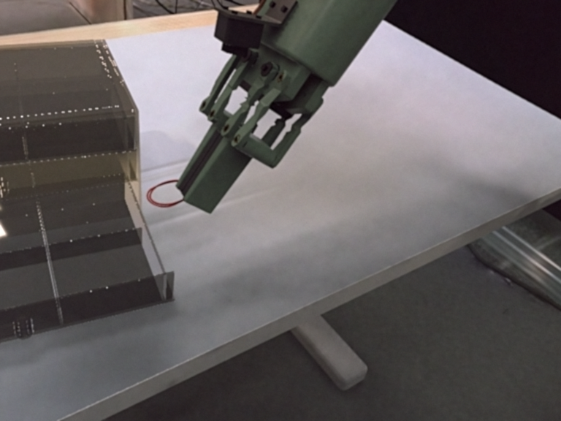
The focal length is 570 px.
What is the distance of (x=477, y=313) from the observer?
52.72 inches

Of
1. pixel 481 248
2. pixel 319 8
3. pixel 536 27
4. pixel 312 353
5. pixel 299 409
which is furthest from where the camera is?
pixel 481 248

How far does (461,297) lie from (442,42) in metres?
0.740

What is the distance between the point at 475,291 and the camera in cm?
139.7

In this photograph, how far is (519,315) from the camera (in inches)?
53.26

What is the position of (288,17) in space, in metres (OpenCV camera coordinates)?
(0.005, -0.120, 0.353)

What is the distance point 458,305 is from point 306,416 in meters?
0.493

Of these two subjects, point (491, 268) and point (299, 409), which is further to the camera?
point (491, 268)

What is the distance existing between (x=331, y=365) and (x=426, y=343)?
25.5cm

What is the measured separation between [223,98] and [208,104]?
1.7cm

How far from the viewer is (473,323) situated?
131.4cm

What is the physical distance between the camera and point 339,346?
1159 millimetres

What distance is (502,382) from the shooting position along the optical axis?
1196 mm

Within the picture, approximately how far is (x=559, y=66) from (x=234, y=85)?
4.141 ft

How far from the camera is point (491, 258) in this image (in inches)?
59.07

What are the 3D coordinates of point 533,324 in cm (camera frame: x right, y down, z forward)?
(59.5, 26.7, 133.6)

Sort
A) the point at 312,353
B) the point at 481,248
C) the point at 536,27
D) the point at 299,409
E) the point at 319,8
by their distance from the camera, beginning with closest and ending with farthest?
the point at 319,8, the point at 299,409, the point at 312,353, the point at 536,27, the point at 481,248

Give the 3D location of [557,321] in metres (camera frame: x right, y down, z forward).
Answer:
(0.660, 0.264, 1.354)

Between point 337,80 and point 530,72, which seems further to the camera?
point 530,72

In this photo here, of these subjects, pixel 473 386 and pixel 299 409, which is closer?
pixel 299 409

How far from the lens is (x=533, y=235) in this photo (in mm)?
1599

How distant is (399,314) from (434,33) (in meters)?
0.834

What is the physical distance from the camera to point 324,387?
1.132m
